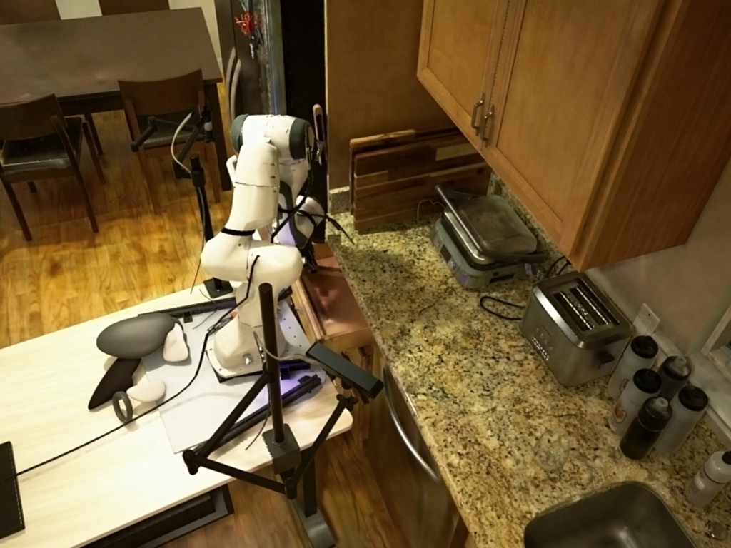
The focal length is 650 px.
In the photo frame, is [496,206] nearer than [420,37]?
No

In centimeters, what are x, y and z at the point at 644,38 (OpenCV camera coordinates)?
(47.8, -40.2, 111.1)

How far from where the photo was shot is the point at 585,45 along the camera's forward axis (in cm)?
126.8

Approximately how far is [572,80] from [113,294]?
2.576m

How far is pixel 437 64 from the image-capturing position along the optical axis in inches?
74.55

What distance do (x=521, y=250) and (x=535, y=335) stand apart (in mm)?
294

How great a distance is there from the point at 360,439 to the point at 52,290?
178.0 centimetres

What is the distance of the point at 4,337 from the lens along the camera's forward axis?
118.55 inches

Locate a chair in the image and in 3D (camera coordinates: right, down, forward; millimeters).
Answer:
(35, 121), at (-1523, -703, 2996)

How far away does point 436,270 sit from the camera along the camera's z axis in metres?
2.144

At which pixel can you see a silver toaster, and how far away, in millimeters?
(585,353), 1705 millimeters

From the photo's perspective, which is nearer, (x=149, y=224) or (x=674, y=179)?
(x=674, y=179)

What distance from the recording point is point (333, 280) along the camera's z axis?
7.617 feet

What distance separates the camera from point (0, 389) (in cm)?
178.5

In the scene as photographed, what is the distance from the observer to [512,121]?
1586mm

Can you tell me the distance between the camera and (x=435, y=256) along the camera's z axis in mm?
2192

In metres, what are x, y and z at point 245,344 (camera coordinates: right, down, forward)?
(-0.328, 0.194, 1.771)

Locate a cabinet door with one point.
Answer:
[567,70]

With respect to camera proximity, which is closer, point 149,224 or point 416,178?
point 416,178

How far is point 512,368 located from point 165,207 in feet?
8.189
